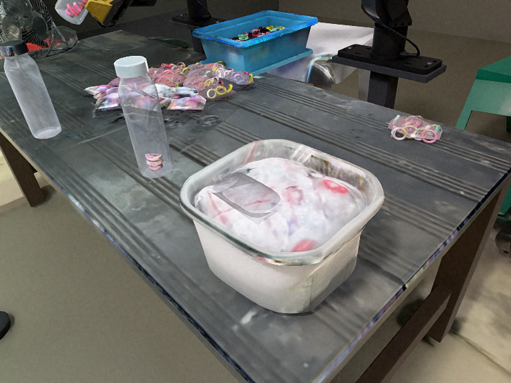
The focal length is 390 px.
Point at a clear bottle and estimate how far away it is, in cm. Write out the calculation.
Position in the image: (35, 104)
Endpoints: (16, 55), (48, 138)
Apparent span = sqrt((48 - 16)^2 + (138 - 55)^2) = 89 px
True span: about 12.9 cm
Distance = focal length * true span / apparent span = 390 * 12.9 / 89 = 56.5 cm
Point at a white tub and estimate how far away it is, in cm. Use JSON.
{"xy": [297, 288], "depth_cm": 30.0}
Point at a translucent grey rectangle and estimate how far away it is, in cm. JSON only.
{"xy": [231, 189], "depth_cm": 32.6}
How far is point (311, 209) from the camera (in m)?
0.31
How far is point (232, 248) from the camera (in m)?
0.30
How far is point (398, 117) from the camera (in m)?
0.58
